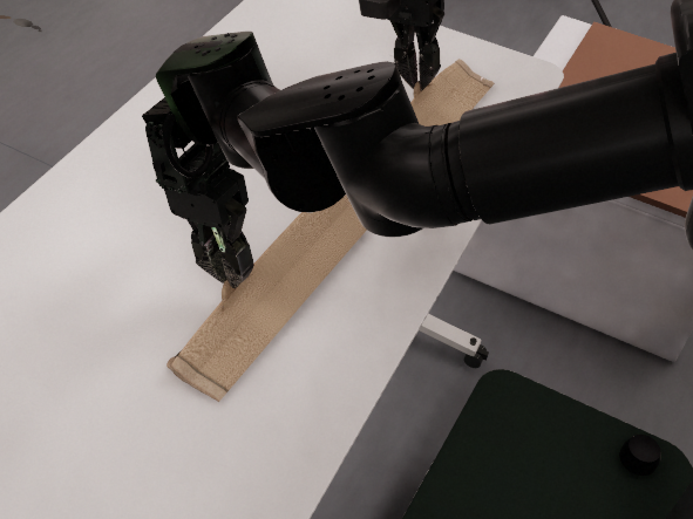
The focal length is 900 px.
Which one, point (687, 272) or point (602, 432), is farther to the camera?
point (687, 272)

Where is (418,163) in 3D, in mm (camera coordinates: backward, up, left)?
(-642, 69, -51)

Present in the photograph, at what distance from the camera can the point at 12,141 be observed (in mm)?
2568

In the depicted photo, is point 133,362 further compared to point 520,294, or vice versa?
point 520,294

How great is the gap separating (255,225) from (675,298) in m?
1.147

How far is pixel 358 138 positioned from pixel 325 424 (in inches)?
19.42

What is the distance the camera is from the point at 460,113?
1484 millimetres

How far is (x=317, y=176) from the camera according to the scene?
773 mm

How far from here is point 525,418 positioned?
5.384 ft

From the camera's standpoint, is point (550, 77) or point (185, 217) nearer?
point (185, 217)

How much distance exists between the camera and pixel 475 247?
2.221 meters

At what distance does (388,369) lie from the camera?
1.132 m

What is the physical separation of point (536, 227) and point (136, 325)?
3.876ft

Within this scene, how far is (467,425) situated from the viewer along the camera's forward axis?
162.2 cm

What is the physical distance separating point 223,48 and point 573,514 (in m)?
1.036

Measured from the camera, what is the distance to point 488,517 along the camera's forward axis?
4.928 ft

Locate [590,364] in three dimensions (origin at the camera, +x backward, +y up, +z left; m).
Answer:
(-2.139, -0.251, -0.582)
